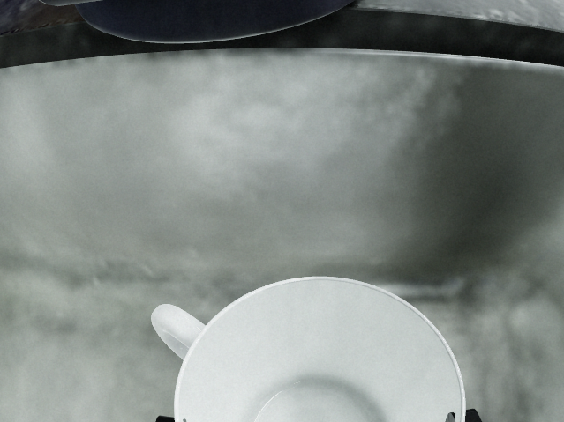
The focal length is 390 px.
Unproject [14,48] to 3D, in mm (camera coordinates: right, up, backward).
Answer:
(-80, 45, -90)

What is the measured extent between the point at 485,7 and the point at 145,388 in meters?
0.208

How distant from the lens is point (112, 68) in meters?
0.097

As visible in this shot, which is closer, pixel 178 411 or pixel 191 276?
pixel 178 411

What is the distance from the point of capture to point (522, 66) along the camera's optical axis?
0.088 m

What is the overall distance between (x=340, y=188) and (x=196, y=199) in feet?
0.176

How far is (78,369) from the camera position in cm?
17.9

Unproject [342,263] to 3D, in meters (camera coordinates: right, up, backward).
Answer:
(0.028, -0.025, -0.179)

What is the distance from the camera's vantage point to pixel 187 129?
0.116 m

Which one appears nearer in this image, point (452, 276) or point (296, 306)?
point (296, 306)

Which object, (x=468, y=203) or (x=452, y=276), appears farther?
(x=452, y=276)

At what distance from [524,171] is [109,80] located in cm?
14.2

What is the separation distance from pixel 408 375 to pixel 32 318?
200mm

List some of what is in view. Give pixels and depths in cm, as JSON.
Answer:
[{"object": "white cup", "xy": [283, 391], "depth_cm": 16.0}]

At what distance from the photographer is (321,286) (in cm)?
11.5

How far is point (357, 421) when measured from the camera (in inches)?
5.88

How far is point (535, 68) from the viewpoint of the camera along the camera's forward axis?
0.287ft

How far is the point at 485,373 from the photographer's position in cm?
16.5
